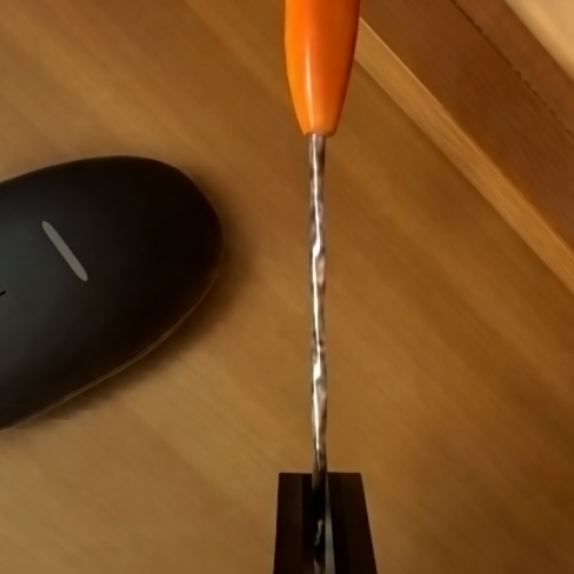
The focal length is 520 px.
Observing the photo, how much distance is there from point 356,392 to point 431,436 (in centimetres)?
3.6

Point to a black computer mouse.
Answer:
(32, 288)

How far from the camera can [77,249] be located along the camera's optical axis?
14.1 centimetres

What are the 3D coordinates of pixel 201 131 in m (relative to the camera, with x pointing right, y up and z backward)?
(-0.031, 0.057, -0.188)

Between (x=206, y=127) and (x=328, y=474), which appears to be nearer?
(x=328, y=474)

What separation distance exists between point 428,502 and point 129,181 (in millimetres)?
158

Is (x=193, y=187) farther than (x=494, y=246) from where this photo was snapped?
No

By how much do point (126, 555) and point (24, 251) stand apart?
9.9 centimetres

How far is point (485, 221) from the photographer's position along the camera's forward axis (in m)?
0.22

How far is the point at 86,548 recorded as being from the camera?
0.16 meters

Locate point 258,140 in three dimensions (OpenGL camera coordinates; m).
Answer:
(-0.011, 0.056, -0.195)

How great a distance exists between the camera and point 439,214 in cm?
21.7

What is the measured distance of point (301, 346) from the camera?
7.53 inches

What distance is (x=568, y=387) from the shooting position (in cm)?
22.8

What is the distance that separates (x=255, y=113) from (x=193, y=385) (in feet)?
0.34

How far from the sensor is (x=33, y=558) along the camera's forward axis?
15.8 centimetres

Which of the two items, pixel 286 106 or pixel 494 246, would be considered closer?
pixel 286 106

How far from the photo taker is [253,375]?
0.18 metres
